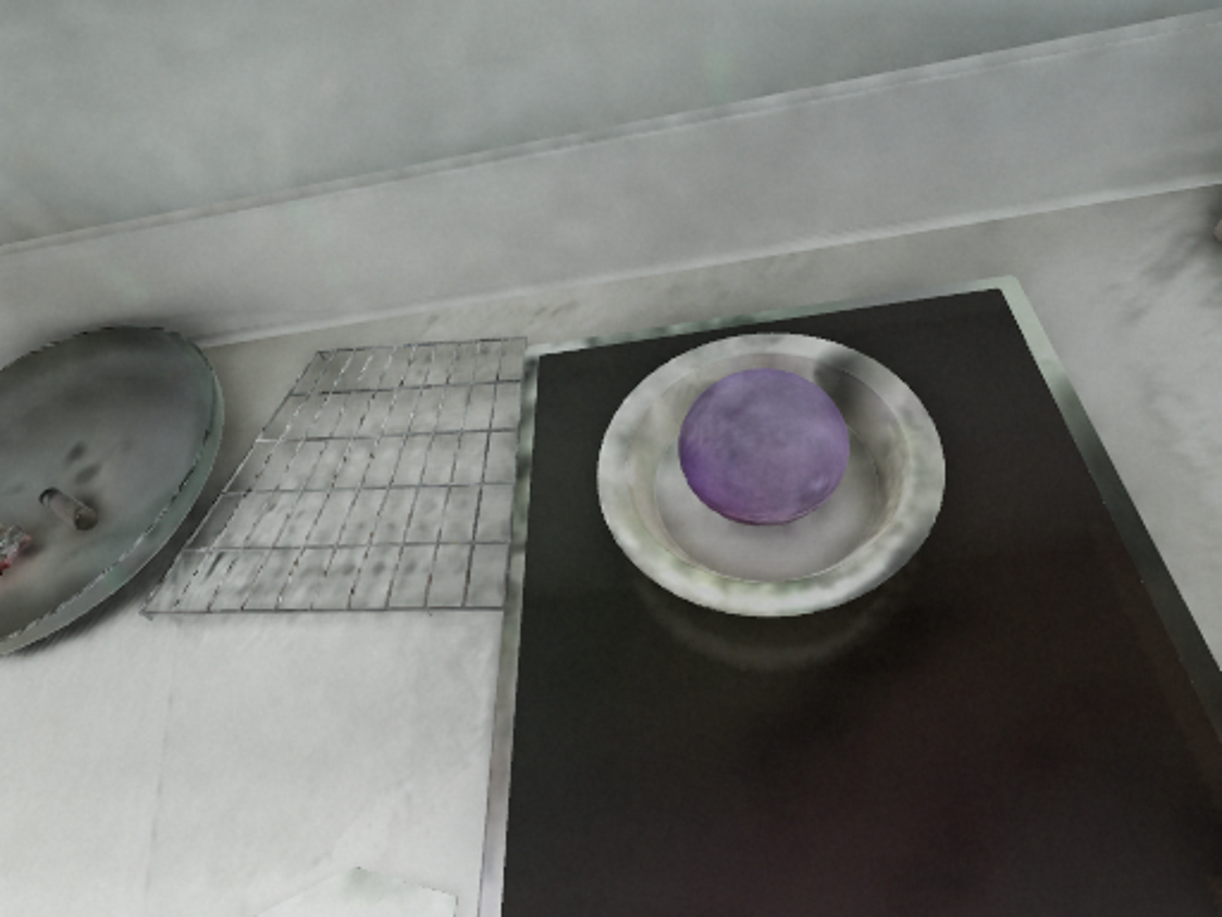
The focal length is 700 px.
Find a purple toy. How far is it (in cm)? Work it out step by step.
Position in the image: (795, 431)
Endpoints: (677, 446), (849, 446)
Size in pixels = 849 - 677 = 172 px
Actual size ≈ 7.8 cm
Distance from the camera = focal length * actual size / size in pixels = 700 * 7.8 / 172 = 31.7 cm
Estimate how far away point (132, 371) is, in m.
0.526
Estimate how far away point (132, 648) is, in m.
0.397
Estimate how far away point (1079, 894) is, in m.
0.252
